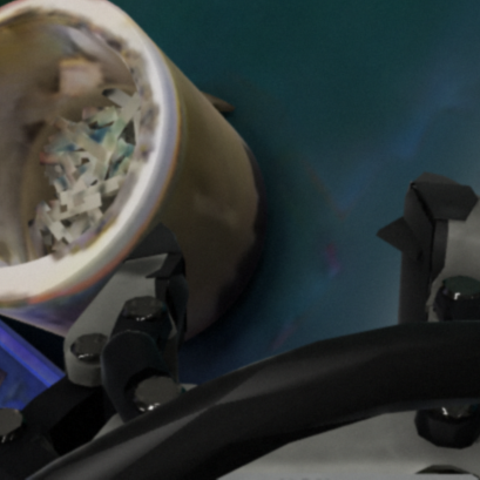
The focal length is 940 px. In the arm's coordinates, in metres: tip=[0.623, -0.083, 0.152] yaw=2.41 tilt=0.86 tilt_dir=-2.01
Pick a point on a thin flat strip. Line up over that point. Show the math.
Thin flat strip: at (89, 141)
Spot straight below the gripper: (390, 361)
Offset right in the image ≈ -0.105 m
Offset up in the image ≈ 0.084 m
Image right, in the arm's axes = (cos(yaw), sin(yaw)) = (cos(2.41), sin(2.41)) = (-0.744, 0.668)
Image up, in the arm's axes = (-sin(yaw), cos(yaw)) = (-0.668, -0.744)
Move = offset right × image right + offset up × image up = -0.105 × (-0.744, 0.668) + 0.084 × (-0.668, -0.744) = (0.022, -0.133) m
Target = tip + move = (0.623, -0.083) + (0.022, -0.133) = (0.645, -0.216) m
Length of the move = √(0.022² + (-0.133)²) = 0.135 m
Lined up to begin with (within 0.02 m)? 0.135 ≥ 0.02, so no
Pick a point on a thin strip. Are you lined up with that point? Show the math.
Thin strip: at (55, 225)
Spot straight below the gripper: (390, 361)
Offset right in the image ≈ -0.125 m
Offset up in the image ≈ 0.056 m
Image right, in the arm's axes = (cos(yaw), sin(yaw)) = (cos(2.41), sin(2.41)) = (-0.744, 0.668)
Image up, in the arm's axes = (-sin(yaw), cos(yaw)) = (-0.668, -0.744)
Move = offset right × image right + offset up × image up = -0.125 × (-0.744, 0.668) + 0.056 × (-0.668, -0.744) = (0.056, -0.125) m
Target = tip + move = (0.623, -0.083) + (0.056, -0.125) = (0.679, -0.208) m
Length of the move = √(0.056² + (-0.125)²) = 0.137 m
Lined up (within 0.02 m)? 0.137 ≥ 0.02, so no
